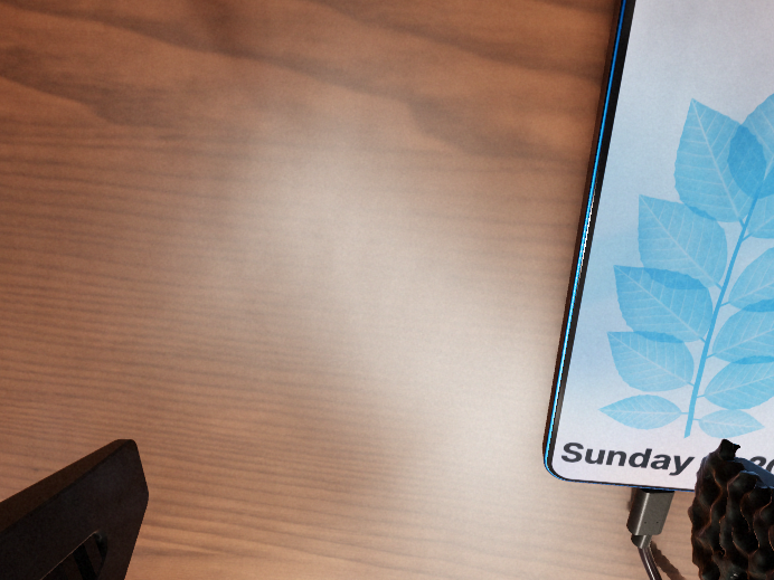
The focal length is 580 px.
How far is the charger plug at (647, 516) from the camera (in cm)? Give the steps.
True span ≈ 1.2 cm
Opposite edges: (630, 510), (665, 522)
Span in pixels = √((665 − 630)² + (522 − 510)²) = 37 px
Distance from the camera = focal length × true span / span in pixels = 580 × 1.2 / 37 = 18.8 cm
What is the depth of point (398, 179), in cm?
14.7
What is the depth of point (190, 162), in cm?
15.0
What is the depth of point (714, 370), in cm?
16.0
